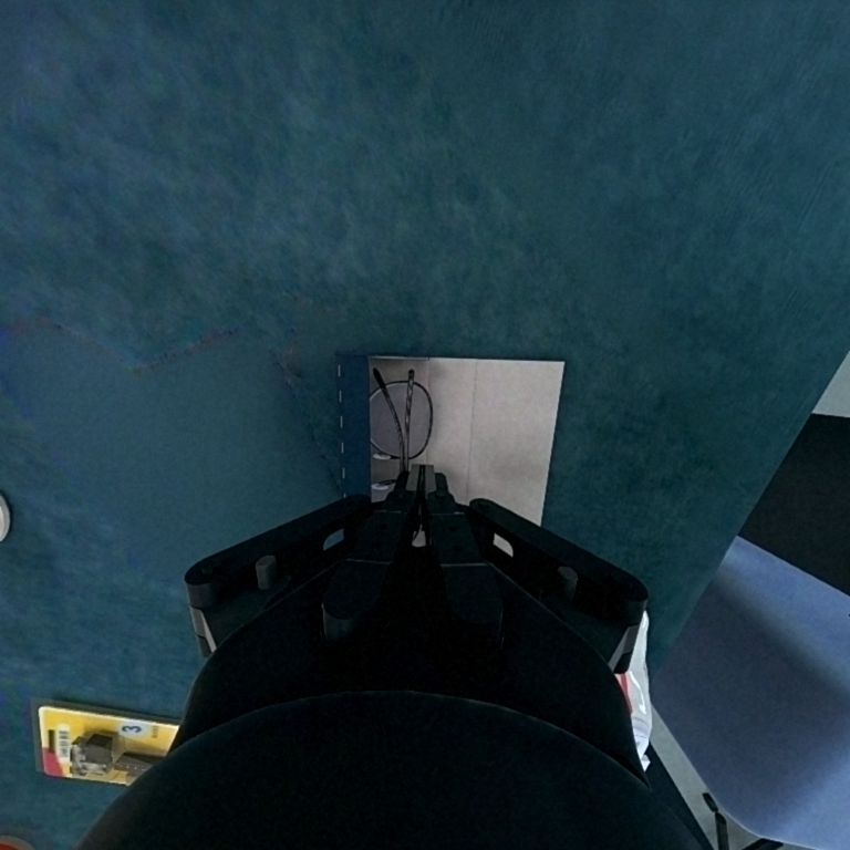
Which one's closer to my fingers, the eyeglasses @ (401, 437) or the point at (529, 503)?
eyeglasses @ (401, 437)

how to center the jaws on the point at (59, 762)? left or right, up or down, how much
[inches] Digits only. Use signs: + is right and up.
[-13.4, -11.5]

how far left right up down to get on the point at (796, 493)
[inches] Digits only. Positive means right and up.
[14.0, -1.9]

Checking: how far is the point at (796, 493) from my camera right now, in inches? Digits only.
9.5

The point at (59, 762): how far in front of the fingers, along the direction the hand points, in inches? Digits only.
0.7

